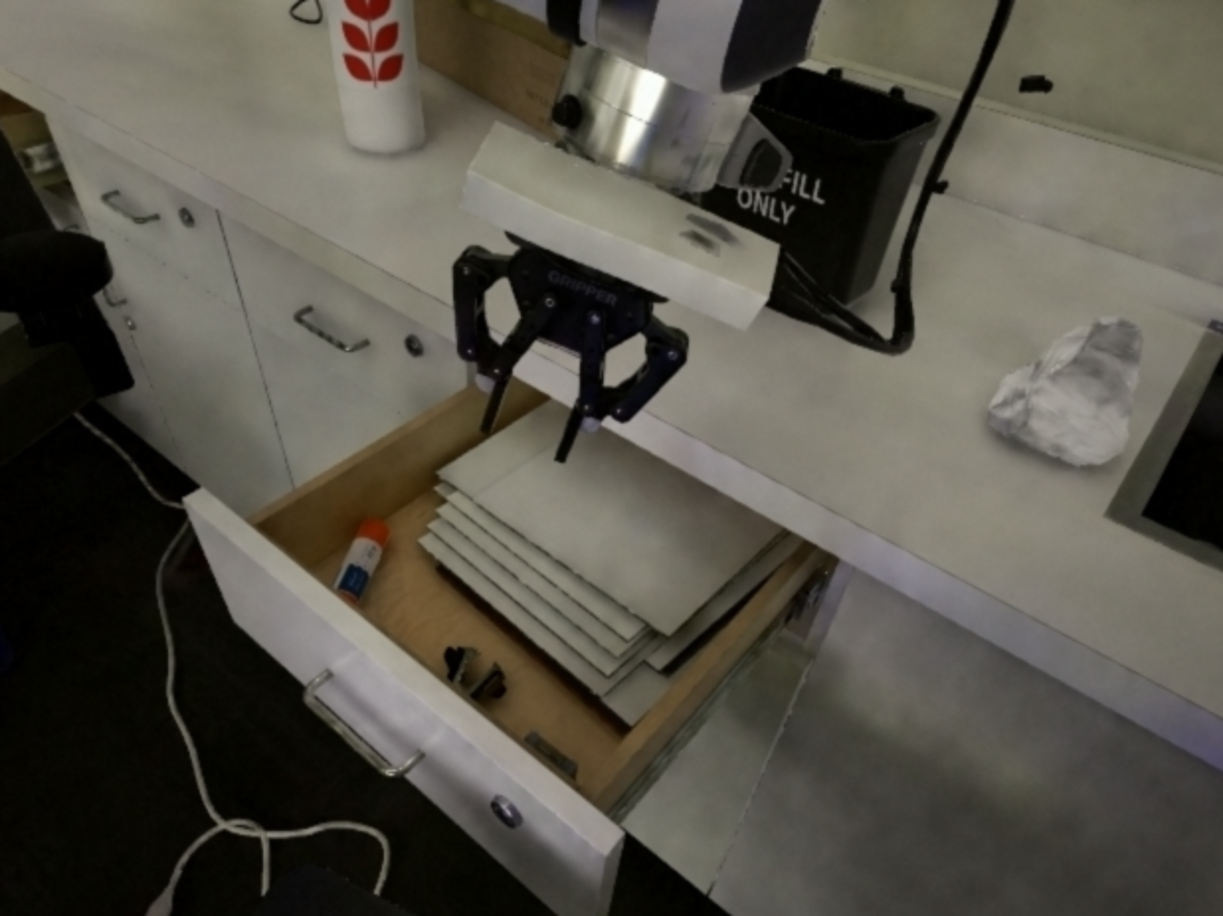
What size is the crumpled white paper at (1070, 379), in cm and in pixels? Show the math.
True size ≈ 10.0 cm
Edges: (1048, 454), (1088, 322)
Size in the image = √((1088 - 1048)² + (454 - 322)²) = 138 px
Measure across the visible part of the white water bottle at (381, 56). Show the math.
True size ≈ 8.9 cm
Edges: (334, 61), (415, 54)
Size in the image = √((415 - 334)² + (61 - 54)²) = 81 px
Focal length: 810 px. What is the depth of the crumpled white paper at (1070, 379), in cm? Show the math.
Distance = focal length · true size / size in the image = 810 · 10.0 / 138 = 58.7 cm
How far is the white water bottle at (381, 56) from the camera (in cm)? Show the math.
Distance = focal length · true size / size in the image = 810 · 8.9 / 81 = 89.0 cm
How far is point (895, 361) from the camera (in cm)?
72.5
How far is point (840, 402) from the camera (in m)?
0.677
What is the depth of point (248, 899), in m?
1.199
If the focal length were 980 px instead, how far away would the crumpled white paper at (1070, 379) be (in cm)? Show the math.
Distance = focal length · true size / size in the image = 980 · 10.0 / 138 = 71.0 cm
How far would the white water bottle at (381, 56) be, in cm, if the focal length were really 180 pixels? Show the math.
Distance = focal length · true size / size in the image = 180 · 8.9 / 81 = 19.8 cm
